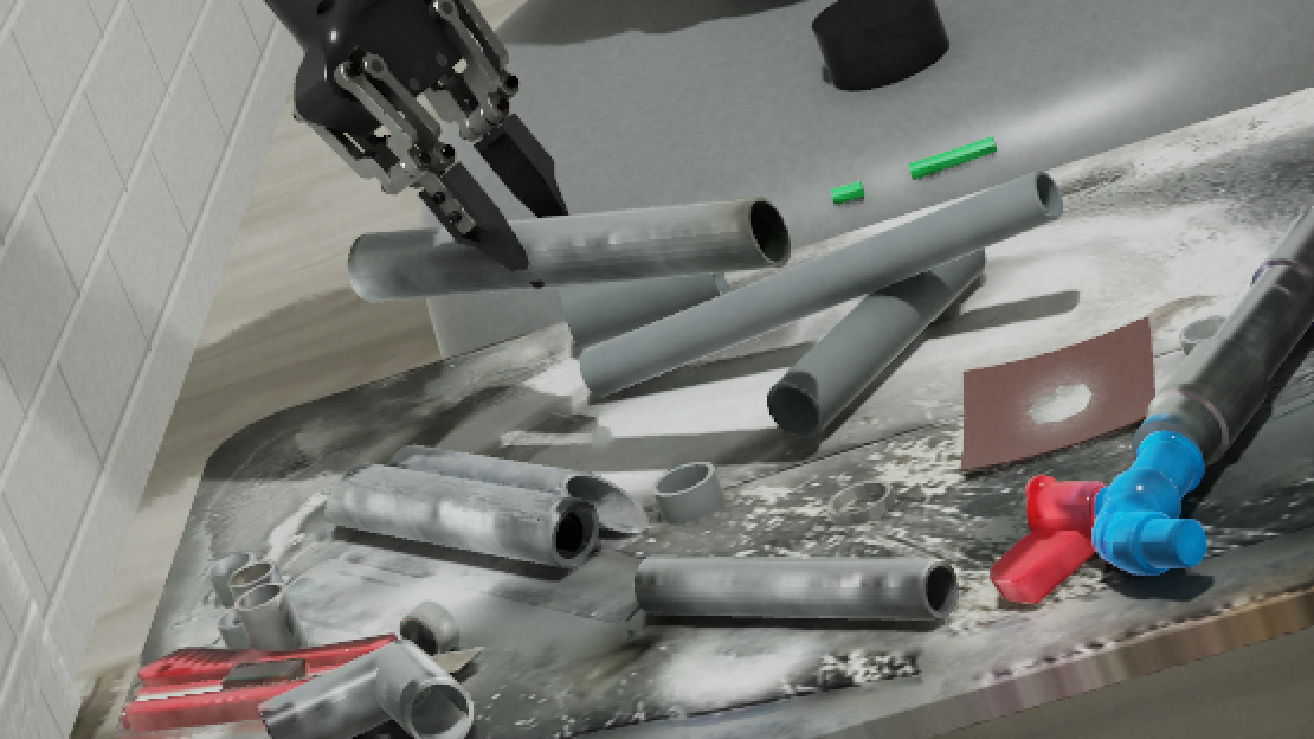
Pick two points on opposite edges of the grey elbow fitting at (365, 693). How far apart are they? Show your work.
Actual size ≈ 3.0 cm
Opposite edges: (365, 653), (365, 731)
Size in pixels = 731 − 653 = 78 px
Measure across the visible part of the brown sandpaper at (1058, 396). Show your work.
Actual size ≈ 7.8 cm
Opposite edges: (963, 425), (1152, 368)
Size in pixels = √((1152 − 963)² + (425 − 368)²) = 197 px
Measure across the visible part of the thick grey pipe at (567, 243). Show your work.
Actual size ≈ 2.9 cm
Opposite edges: (565, 215), (572, 286)
Size in pixels = √((572 − 565)² + (286 − 215)²) = 71 px
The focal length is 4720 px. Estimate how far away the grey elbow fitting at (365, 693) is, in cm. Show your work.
Distance = focal length × actual size ÷ size in pixels = 4720 × 3.0 ÷ 78 = 181.5 cm
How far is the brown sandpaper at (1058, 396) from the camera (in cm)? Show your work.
Distance = focal length × actual size ÷ size in pixels = 4720 × 7.8 ÷ 197 = 186.9 cm
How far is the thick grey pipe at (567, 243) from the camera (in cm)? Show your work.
Distance = focal length × actual size ÷ size in pixels = 4720 × 2.9 ÷ 71 = 192.8 cm
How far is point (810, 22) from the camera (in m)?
2.357
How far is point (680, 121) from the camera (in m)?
2.305
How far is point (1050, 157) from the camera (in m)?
2.187
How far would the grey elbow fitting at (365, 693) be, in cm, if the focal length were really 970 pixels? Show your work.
Distance = focal length × actual size ÷ size in pixels = 970 × 3.0 ÷ 78 = 37.3 cm
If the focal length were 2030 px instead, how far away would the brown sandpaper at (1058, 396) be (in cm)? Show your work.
Distance = focal length × actual size ÷ size in pixels = 2030 × 7.8 ÷ 197 = 80.4 cm
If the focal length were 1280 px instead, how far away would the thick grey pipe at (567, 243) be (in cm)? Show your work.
Distance = focal length × actual size ÷ size in pixels = 1280 × 2.9 ÷ 71 = 52.3 cm
